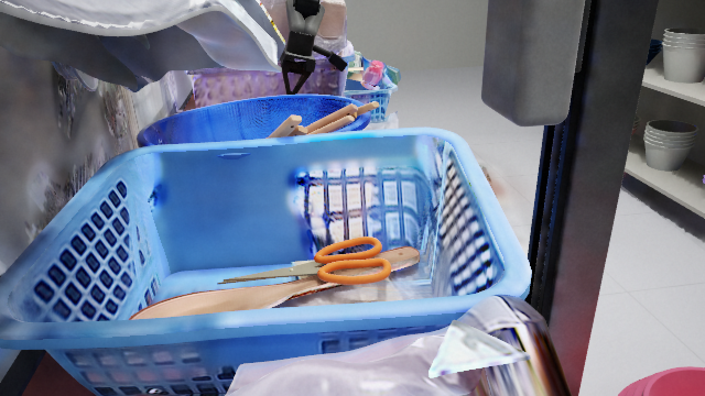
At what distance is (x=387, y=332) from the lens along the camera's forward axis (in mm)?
395

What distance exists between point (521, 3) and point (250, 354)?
62.6 centimetres

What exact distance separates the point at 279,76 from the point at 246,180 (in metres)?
0.676

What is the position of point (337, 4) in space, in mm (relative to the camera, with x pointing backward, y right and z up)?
(-1219, -35, 454)

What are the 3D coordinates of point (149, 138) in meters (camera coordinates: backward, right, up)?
(-0.762, -0.298, 0.088)

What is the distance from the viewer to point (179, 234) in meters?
0.649

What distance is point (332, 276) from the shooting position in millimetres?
552

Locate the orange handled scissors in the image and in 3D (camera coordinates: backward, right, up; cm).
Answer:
(350, 259), at (-58.8, -0.2, -6.9)

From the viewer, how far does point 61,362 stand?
415mm

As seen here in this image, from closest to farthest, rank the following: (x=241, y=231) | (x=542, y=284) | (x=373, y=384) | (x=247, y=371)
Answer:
(x=373, y=384) → (x=247, y=371) → (x=241, y=231) → (x=542, y=284)

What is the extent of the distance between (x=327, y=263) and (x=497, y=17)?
1.701 feet

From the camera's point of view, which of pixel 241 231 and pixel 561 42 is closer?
pixel 241 231

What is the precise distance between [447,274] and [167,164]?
35.8cm

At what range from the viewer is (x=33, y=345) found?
0.365 metres

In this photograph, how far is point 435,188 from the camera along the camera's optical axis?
24.20 inches

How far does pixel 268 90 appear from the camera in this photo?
4.160 ft

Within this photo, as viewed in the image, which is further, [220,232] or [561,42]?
[561,42]

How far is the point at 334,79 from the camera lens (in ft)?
4.171
